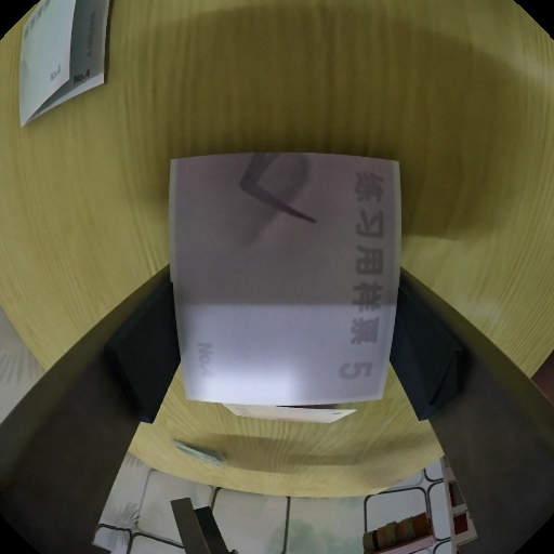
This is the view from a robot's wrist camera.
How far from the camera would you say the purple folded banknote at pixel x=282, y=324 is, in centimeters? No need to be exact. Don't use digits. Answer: Six centimetres
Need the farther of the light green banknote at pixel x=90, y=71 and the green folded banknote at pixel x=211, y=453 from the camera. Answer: The green folded banknote
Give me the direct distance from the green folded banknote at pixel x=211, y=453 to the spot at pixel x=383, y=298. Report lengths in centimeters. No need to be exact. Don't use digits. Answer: Thirty-two centimetres
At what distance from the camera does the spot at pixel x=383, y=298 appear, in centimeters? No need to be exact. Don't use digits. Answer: Six centimetres
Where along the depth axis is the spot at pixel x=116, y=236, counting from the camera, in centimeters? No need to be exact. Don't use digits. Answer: Ten centimetres
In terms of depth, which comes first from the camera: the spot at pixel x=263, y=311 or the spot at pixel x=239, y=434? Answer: The spot at pixel x=263, y=311
